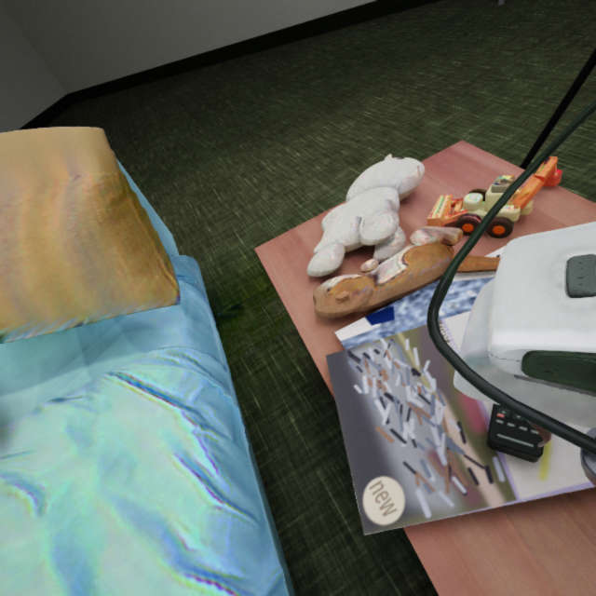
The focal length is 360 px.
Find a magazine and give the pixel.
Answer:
(373, 328)

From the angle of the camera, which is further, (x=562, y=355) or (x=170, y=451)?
(x=170, y=451)

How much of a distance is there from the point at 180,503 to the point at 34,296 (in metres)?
0.33

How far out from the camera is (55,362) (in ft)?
2.24

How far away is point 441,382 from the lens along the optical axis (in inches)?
15.43

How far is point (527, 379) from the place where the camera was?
18.2 centimetres

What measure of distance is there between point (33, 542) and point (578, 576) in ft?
1.95

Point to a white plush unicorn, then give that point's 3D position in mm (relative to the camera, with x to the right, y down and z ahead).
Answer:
(352,230), at (81, -100, 539)

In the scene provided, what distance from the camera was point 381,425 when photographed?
38.2cm

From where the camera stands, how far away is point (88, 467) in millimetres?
516

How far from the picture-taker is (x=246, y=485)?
460 mm

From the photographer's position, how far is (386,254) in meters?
0.53

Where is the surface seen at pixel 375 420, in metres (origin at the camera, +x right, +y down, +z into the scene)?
(0.083, 0.131, 0.387)

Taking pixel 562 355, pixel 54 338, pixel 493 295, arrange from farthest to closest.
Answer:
pixel 54 338
pixel 493 295
pixel 562 355

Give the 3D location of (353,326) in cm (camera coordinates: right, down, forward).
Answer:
(7.3, 3.8, 47.9)

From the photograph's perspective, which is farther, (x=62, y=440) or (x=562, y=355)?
(x=62, y=440)

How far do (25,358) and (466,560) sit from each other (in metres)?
0.81

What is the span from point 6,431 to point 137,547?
0.36 meters

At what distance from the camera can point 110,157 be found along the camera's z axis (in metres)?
0.54
